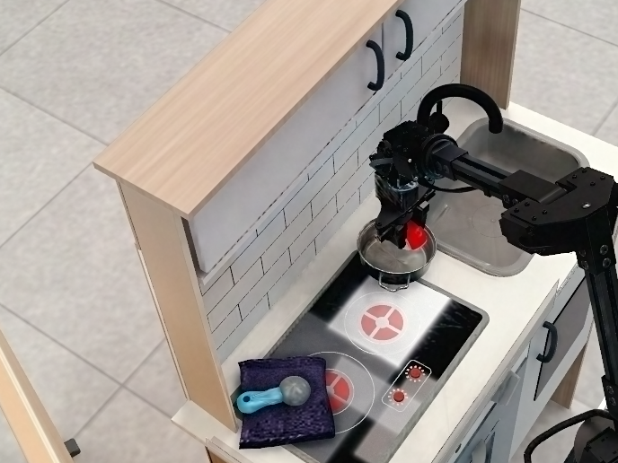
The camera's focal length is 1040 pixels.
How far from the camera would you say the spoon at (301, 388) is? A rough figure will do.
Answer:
Approximately 1.2 m.
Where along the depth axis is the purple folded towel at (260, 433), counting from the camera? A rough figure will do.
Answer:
Close to 1.2 m.
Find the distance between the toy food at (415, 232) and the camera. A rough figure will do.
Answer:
The camera is 1.3 m from the toy food at (415, 232).
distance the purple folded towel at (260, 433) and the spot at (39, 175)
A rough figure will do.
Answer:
approx 1.4 m
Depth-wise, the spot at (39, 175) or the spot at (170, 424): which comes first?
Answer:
It's the spot at (170, 424).
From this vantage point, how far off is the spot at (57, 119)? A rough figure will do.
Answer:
About 2.5 m from the camera.
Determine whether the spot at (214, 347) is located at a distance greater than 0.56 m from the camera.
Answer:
yep
